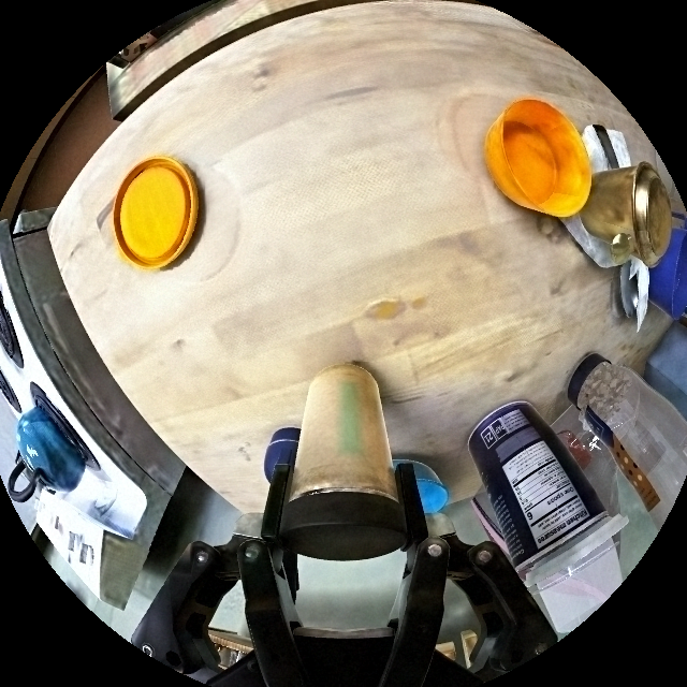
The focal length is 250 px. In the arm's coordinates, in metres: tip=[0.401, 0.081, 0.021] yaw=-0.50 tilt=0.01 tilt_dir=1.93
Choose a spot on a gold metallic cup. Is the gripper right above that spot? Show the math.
Gold metallic cup: at (605, 229)
Spot straight below the gripper: (343, 388)
Gap right in the picture: about 0.182 m
Gap up in the picture: about 0.132 m
Picture right, in the arm's axes = (cos(yaw), sin(yaw)) = (cos(-0.50), sin(-0.50)) = (0.878, -0.479)
Picture up, in the arm's axes = (-sin(yaw), cos(yaw)) = (0.479, 0.878)
Move = gap right * picture right + gap up * picture up = 0.182 * (0.878, -0.479) + 0.132 * (0.479, 0.878) = (0.223, 0.029) m
New position = tip + move = (0.401, 0.081) + (0.223, 0.029) = (0.624, 0.110) m
Length of the move = sqrt(0.223^2 + 0.029^2) = 0.225 m
Lined up (within 0.02 m)? 0.225 >= 0.02, so no
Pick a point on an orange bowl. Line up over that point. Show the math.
Orange bowl: at (549, 171)
Spot straight below the gripper: (343, 388)
Gap right in the picture: about 0.142 m
Gap up in the picture: about 0.163 m
Picture right, in the arm's axes = (cos(yaw), sin(yaw)) = (cos(-0.50), sin(-0.50)) = (0.878, -0.479)
Picture up, in the arm's axes = (-sin(yaw), cos(yaw)) = (0.479, 0.878)
Move = gap right * picture right + gap up * picture up = 0.142 * (0.878, -0.479) + 0.163 * (0.479, 0.878) = (0.203, 0.075) m
New position = tip + move = (0.401, 0.081) + (0.203, 0.075) = (0.604, 0.156) m
Length of the move = sqrt(0.203^2 + 0.075^2) = 0.216 m
Already lined up (within 0.02 m)? 0.216 >= 0.02, so no
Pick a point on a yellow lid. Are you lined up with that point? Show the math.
Yellow lid: at (150, 209)
Spot straight below the gripper: (343, 388)
Gap right in the picture: about -0.129 m
Gap up in the picture: about 0.130 m
Picture right, in the arm's axes = (cos(yaw), sin(yaw)) = (cos(-0.50), sin(-0.50)) = (0.878, -0.479)
Picture up, in the arm's axes = (-sin(yaw), cos(yaw)) = (0.479, 0.878)
Move = gap right * picture right + gap up * picture up = -0.129 * (0.878, -0.479) + 0.130 * (0.479, 0.878) = (-0.051, 0.176) m
New position = tip + move = (0.401, 0.081) + (-0.051, 0.176) = (0.350, 0.257) m
Length of the move = sqrt((-0.051)^2 + 0.176^2) = 0.183 m
Lined up (within 0.02 m)? 0.183 >= 0.02, so no
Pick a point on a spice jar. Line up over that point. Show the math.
Spice jar: at (350, 415)
Spot straight below the gripper: (343, 388)
Gap right in the picture: about 0.004 m
Gap up in the picture: about 0.023 m, ignoring height (the point only appears below the landing spot because of the viewpoint)
Picture right, in the arm's axes = (cos(yaw), sin(yaw)) = (cos(-0.50), sin(-0.50)) = (0.878, -0.479)
Picture up, in the arm's axes = (-sin(yaw), cos(yaw)) = (0.479, 0.878)
Move = gap right * picture right + gap up * picture up = 0.004 * (0.878, -0.479) + 0.023 * (0.479, 0.878) = (0.015, 0.018) m
New position = tip + move = (0.401, 0.081) + (0.015, 0.018) = (0.416, 0.099) m
Length of the move = sqrt(0.015^2 + 0.018^2) = 0.023 m
Already lined up (within 0.02 m)? 0.023 >= 0.02, so no
